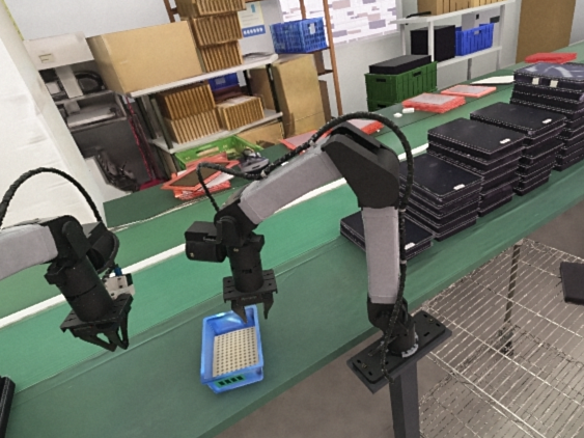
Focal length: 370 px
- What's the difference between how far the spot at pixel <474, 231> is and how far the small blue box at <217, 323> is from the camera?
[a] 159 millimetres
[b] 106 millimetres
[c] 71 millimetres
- a
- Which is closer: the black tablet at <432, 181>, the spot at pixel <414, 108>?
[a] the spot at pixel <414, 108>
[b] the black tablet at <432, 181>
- b
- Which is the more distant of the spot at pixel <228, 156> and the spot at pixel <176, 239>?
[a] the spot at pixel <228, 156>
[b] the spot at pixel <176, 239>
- a
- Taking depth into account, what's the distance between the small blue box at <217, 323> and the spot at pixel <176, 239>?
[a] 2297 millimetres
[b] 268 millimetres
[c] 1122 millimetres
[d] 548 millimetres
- d
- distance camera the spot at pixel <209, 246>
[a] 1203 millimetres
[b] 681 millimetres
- b
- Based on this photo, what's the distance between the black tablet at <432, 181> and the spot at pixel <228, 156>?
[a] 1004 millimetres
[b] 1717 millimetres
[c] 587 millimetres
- b
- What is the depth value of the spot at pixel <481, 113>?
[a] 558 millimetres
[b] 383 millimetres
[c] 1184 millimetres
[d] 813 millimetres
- c
